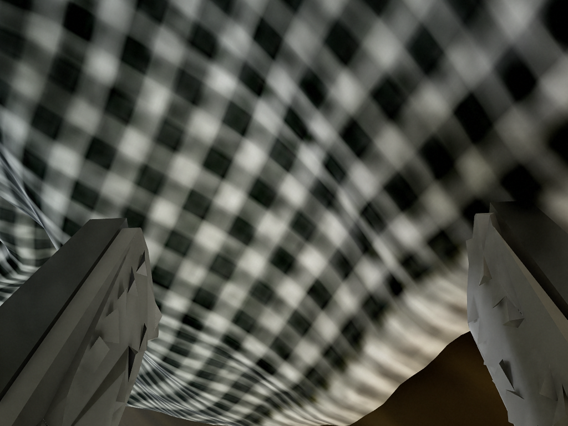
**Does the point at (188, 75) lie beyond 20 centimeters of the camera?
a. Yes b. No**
b

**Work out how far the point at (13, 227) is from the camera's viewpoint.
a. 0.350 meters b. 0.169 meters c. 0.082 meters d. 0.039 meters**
b

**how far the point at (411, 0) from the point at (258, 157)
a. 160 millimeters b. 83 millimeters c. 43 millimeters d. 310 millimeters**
c

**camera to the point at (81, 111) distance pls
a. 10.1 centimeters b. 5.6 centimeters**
a

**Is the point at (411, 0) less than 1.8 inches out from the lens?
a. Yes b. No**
b

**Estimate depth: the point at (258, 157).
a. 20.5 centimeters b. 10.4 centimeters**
b

